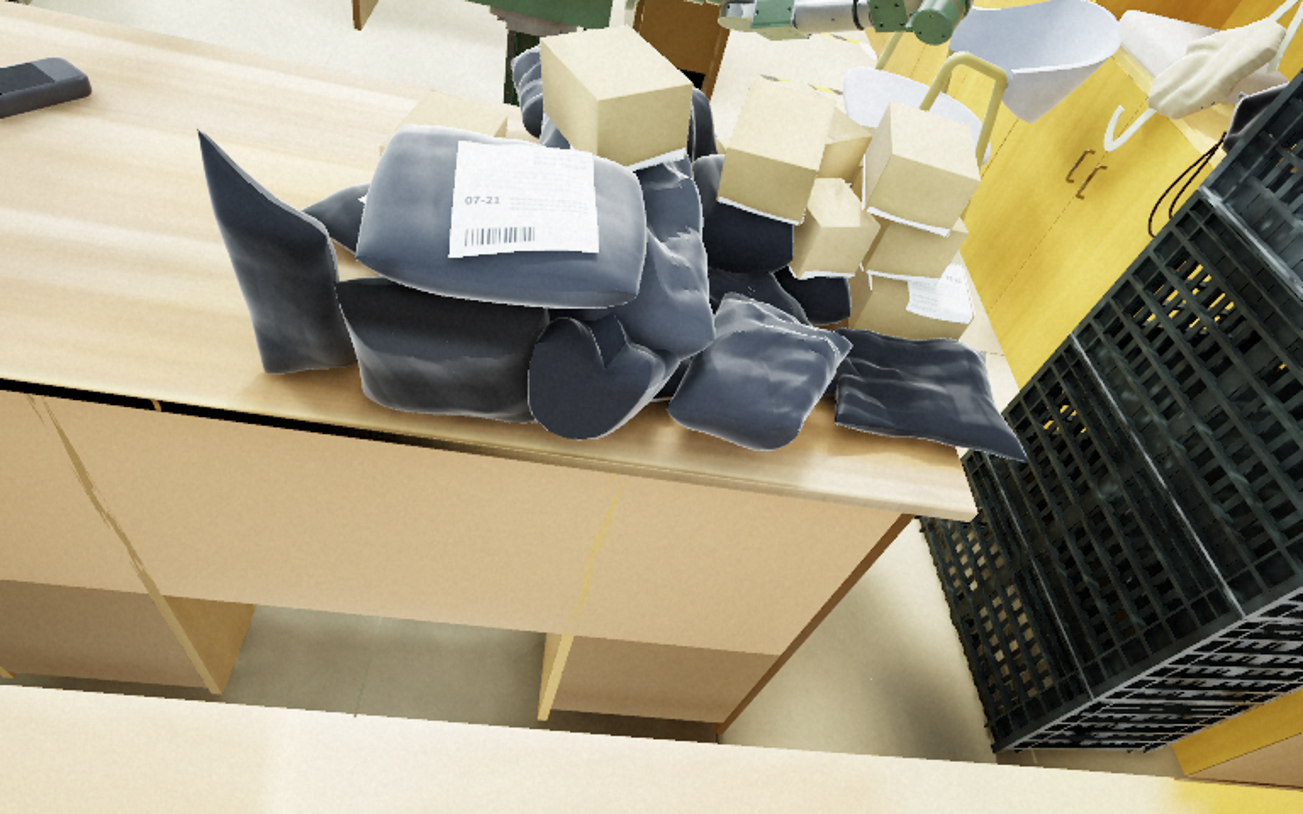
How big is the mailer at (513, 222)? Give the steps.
Real size ≈ 20.3 cm
Edge pixels: (366, 196), (646, 247)
Size in the image = sqrt((646 - 366)^2 + (247 - 196)^2) = 285 px
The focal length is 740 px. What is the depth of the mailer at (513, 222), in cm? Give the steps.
Depth = focal length * real size / size in the image = 740 * 20.3 / 285 = 52.7 cm
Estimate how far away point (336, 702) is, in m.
1.17
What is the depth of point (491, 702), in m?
1.21
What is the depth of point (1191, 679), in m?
1.07
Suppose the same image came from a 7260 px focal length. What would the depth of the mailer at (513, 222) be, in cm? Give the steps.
Depth = focal length * real size / size in the image = 7260 * 20.3 / 285 = 517.1 cm
